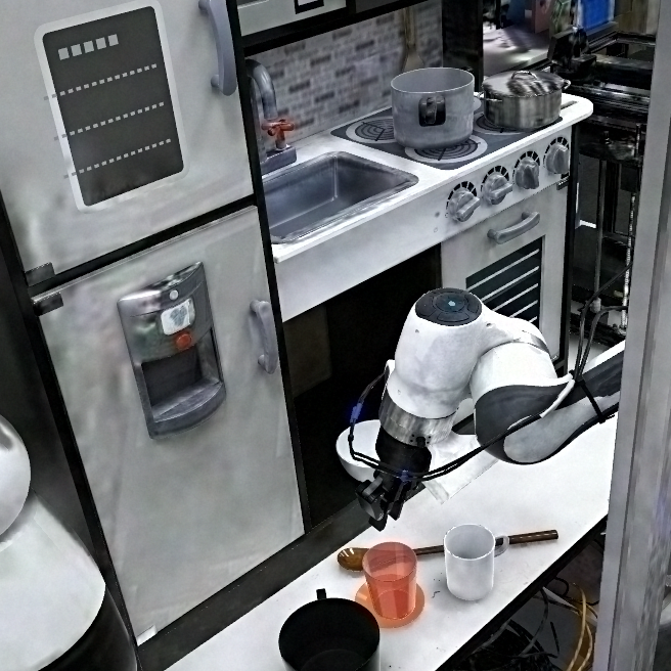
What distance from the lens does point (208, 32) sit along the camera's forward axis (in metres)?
0.96

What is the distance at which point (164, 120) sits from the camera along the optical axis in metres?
0.96

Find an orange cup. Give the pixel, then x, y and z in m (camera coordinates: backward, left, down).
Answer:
(389, 571), at (-1.324, -0.076, 0.332)

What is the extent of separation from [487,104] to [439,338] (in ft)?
1.79

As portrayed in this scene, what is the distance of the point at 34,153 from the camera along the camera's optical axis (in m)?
0.88

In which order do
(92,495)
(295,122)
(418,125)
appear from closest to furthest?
(92,495) < (418,125) < (295,122)

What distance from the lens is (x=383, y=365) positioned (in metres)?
1.55

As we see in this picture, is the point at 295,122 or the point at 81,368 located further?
the point at 295,122

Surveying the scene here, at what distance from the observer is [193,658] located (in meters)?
1.27

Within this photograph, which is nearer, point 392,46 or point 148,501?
point 148,501

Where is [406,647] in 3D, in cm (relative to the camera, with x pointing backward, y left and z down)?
(-125.5, -9.5, 41.7)

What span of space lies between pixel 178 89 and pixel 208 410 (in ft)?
1.21

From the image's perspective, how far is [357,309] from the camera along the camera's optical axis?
153.9cm

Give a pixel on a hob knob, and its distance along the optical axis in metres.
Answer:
[464, 198], 1.314 metres

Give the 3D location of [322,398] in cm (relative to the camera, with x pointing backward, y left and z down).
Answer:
(-162.5, 2.2, 10.8)

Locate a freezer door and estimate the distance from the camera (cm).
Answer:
[157, 124], 95.4 cm

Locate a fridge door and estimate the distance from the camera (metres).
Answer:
(166, 317), 1.014 metres

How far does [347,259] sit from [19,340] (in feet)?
1.42

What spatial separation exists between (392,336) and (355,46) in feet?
1.47

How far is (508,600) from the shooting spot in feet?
4.29

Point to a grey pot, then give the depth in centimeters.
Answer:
(429, 95), 130.9 centimeters

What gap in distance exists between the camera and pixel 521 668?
1.59 metres
